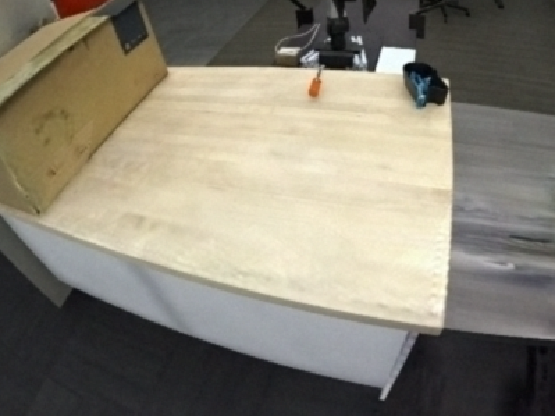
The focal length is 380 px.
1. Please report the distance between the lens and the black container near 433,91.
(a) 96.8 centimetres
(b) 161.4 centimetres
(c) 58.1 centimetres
a
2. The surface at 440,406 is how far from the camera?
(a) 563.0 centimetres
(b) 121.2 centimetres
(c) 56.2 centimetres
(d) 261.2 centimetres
b
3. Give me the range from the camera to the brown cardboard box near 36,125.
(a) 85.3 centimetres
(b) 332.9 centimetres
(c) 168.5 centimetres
a
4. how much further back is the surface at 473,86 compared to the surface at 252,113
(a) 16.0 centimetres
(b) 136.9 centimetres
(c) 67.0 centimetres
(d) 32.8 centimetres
b
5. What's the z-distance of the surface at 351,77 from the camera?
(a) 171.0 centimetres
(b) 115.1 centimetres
b
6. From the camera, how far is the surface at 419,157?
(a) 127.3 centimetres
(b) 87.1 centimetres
b
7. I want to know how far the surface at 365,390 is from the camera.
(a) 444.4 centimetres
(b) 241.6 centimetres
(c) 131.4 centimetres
c
